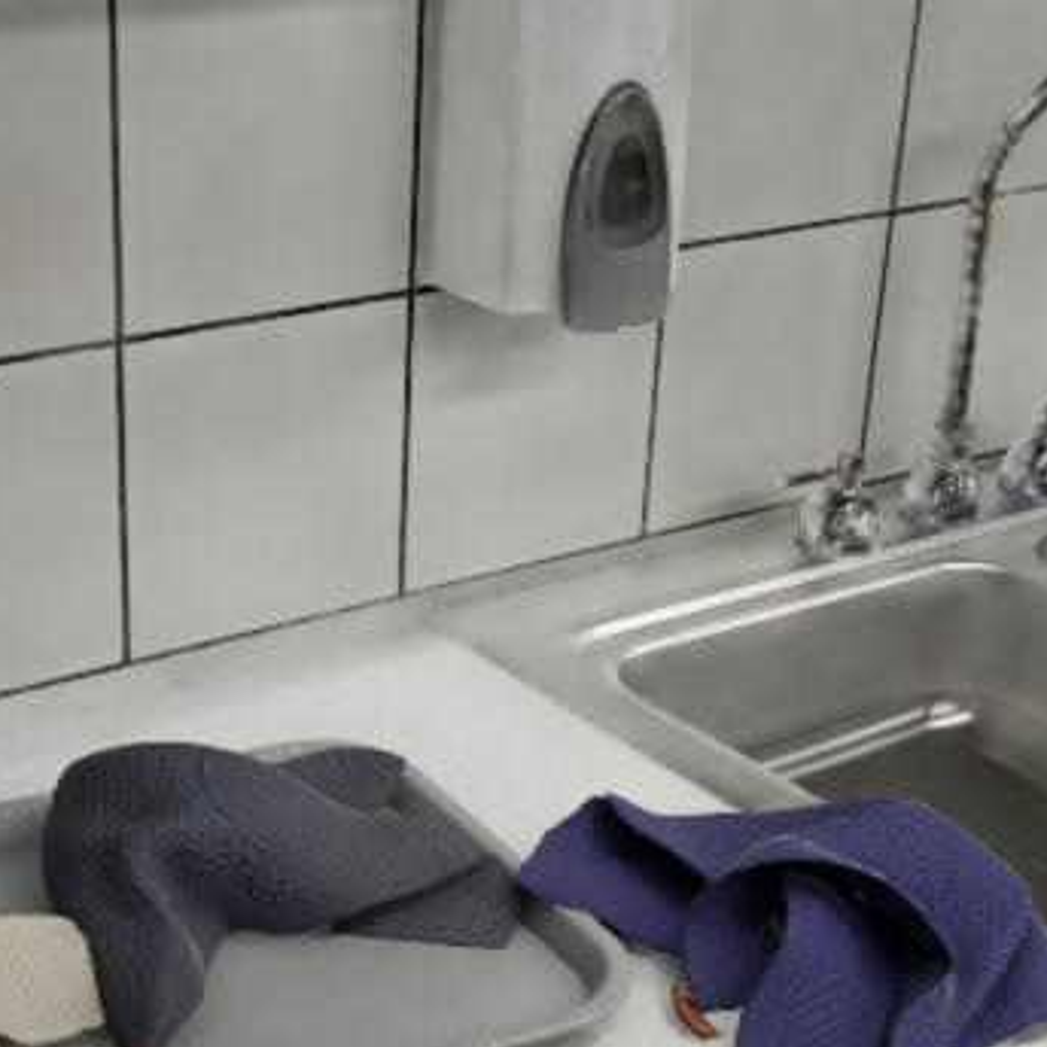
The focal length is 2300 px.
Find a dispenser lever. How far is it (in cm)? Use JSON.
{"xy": [616, 144], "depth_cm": 130.3}
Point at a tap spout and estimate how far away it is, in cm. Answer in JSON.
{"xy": [1021, 117], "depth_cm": 148.8}
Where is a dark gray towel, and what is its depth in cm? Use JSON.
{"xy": [135, 817], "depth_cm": 110.7}
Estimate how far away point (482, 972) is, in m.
1.087
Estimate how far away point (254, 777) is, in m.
1.121
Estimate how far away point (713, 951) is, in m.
1.076
